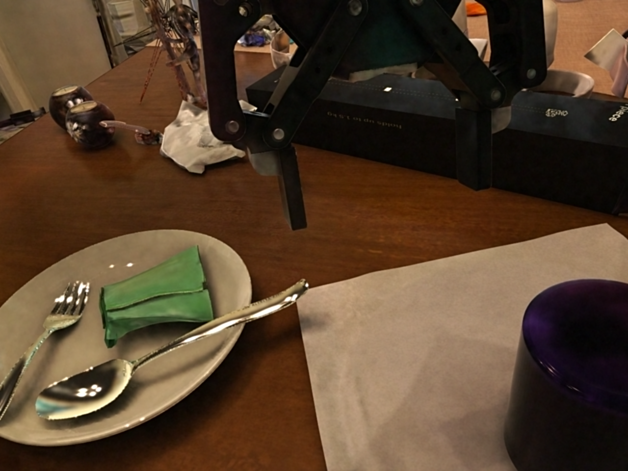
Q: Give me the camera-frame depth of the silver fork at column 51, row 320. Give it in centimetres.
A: 43.4cm
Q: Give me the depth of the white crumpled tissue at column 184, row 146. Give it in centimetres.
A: 64.7cm
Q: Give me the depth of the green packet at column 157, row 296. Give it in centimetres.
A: 40.8cm
